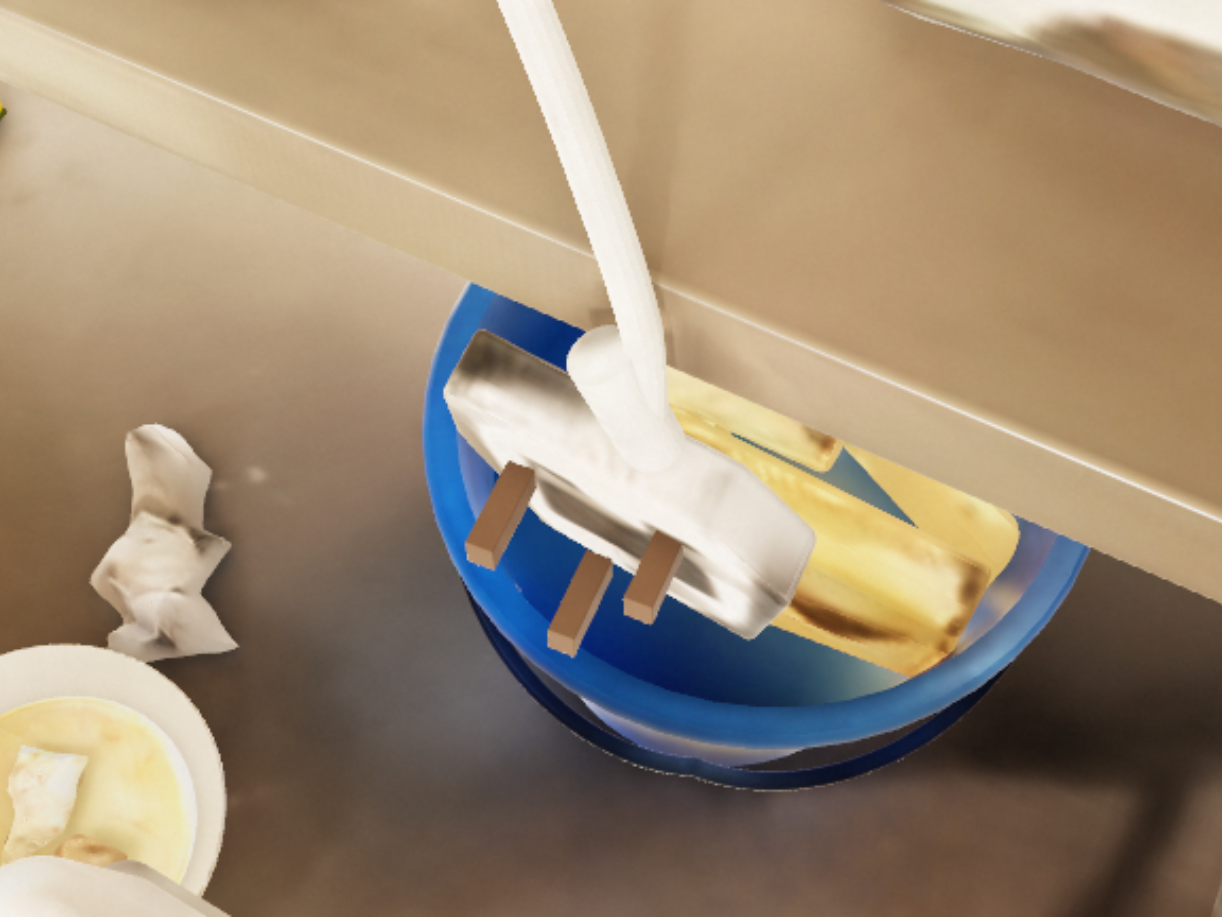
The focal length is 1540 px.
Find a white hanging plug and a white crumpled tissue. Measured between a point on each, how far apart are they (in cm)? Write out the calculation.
White hanging plug: pixel (690, 546), depth ≈ 27.7 cm
White crumpled tissue: pixel (149, 595), depth ≈ 80.1 cm
Offset across the image ≈ 27.6 cm
Depth offset = 80.1 - 27.7 = 52.4 cm
Total distance = sqrt(offset across the image^2 + depth offset^2) = sqrt(27.6^2 + 52.4^2) = 59.2 cm
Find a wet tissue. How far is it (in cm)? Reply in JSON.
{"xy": [39, 784], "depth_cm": 73.6}
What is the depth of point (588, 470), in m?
0.275
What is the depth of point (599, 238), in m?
0.233
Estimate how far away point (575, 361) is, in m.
0.256
